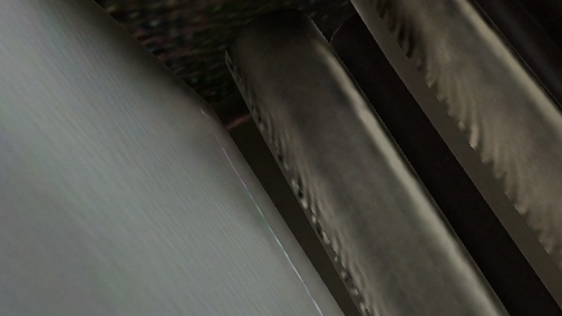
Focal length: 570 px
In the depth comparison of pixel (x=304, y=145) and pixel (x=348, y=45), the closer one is pixel (x=304, y=145).
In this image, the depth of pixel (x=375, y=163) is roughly 9.4 centimetres.
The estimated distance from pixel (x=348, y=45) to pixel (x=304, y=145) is 3.2 centimetres.
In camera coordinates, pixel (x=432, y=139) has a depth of 10.7 centimetres.
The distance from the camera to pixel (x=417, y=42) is 9.8 centimetres.
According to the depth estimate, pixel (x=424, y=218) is 9.1 centimetres from the camera.
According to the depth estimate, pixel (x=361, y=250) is 9.1 centimetres from the camera.
